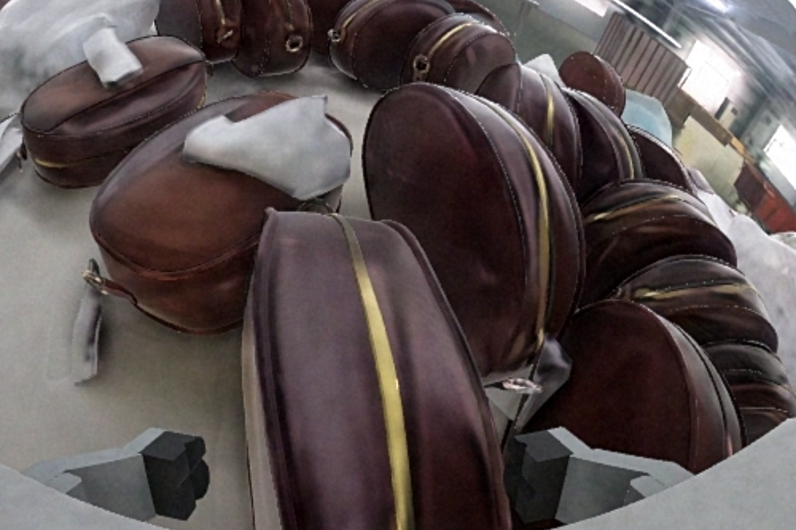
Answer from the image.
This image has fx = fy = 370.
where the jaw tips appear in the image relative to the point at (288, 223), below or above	below
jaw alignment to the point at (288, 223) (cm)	left: 2.8 and up: 6.8
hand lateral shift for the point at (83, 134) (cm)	left: 25.0
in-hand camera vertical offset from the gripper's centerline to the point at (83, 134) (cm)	up: 16.6
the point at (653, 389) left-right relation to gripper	right
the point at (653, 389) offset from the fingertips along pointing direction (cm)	4.7
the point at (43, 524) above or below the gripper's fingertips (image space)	below
